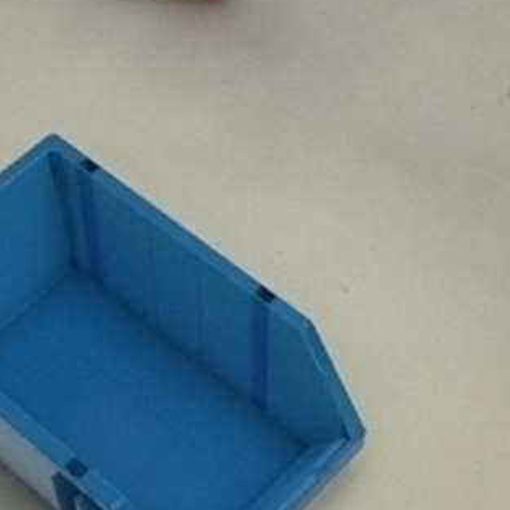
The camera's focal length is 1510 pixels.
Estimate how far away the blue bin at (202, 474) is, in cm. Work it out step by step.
Physical span ~ 16.9 cm
Edge pixels: (16, 472), (213, 247)
Span in pixels = sqrt((213 - 16)**2 + (472 - 247)**2) = 299 px
Depth = focal length * physical span / span in pixels = 1510 * 16.9 / 299 = 85.3 cm
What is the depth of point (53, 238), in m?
0.924
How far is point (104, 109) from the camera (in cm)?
104.1
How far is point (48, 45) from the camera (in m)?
1.075
